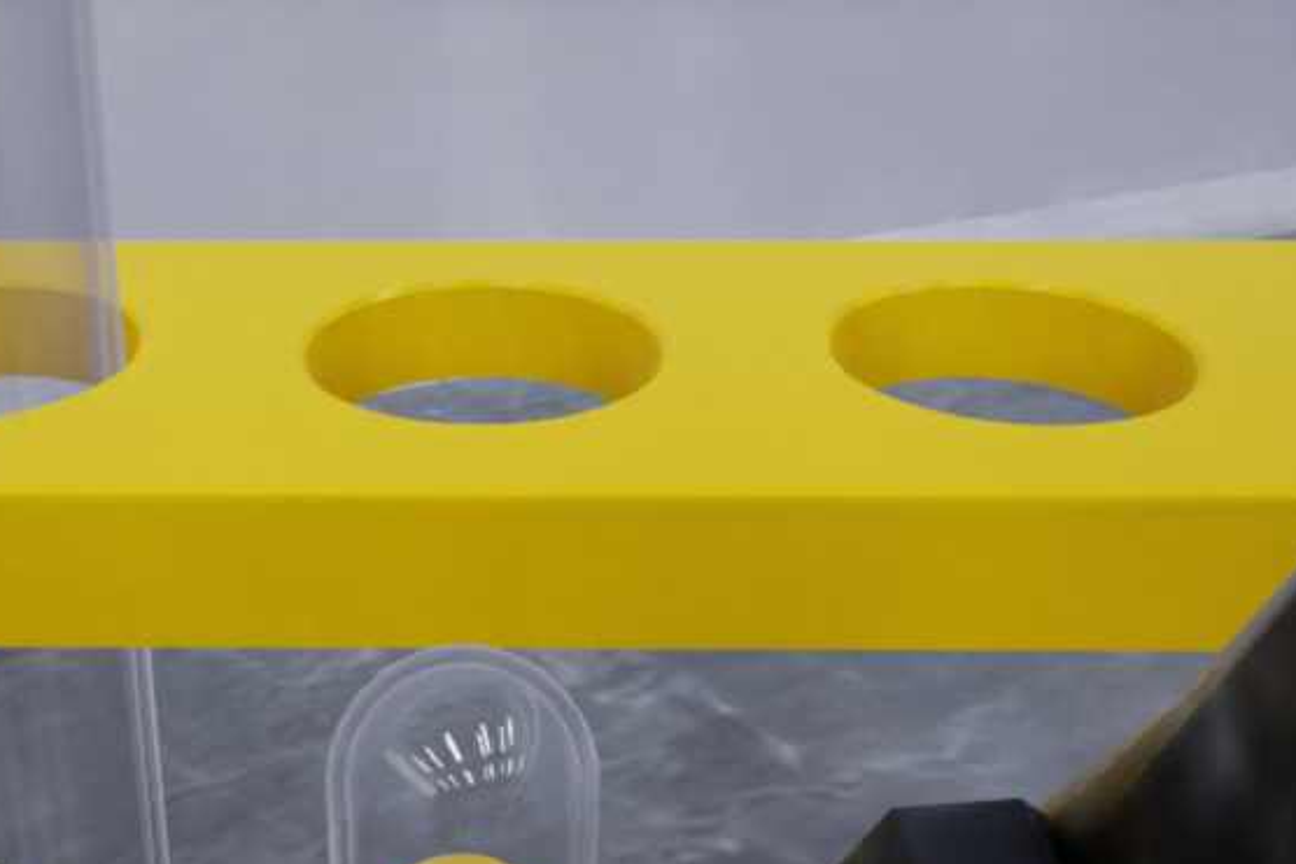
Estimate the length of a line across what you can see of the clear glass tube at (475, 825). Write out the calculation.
Physical size ≈ 1.1 cm
Opposite edges: (329, 825), (599, 825)
Size in pixels = 599 - 329 = 270 px
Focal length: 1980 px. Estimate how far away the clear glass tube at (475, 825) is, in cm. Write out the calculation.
Distance = focal length · physical size / size in pixels = 1980 · 1.1 / 270 = 8.1 cm
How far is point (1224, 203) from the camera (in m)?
0.430
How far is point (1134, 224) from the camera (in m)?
0.419
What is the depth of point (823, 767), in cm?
23.9
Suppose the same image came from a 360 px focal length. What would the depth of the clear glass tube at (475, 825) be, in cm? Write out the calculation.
Distance = focal length · physical size / size in pixels = 360 · 1.1 / 270 = 1.5 cm
